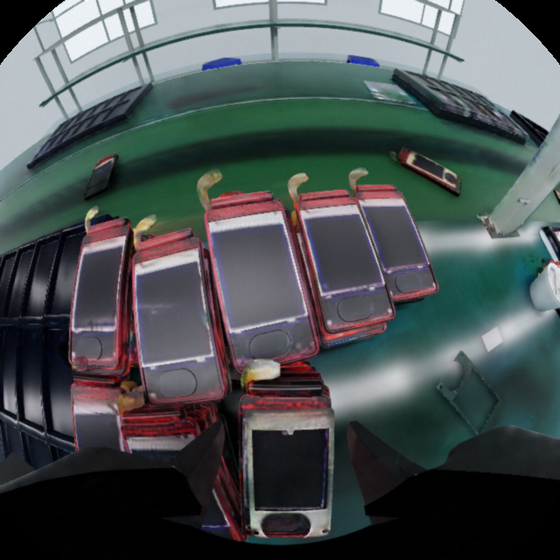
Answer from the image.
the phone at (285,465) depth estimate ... 0.11m
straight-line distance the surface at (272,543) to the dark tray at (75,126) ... 1.03m
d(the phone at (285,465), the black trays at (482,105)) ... 0.99m
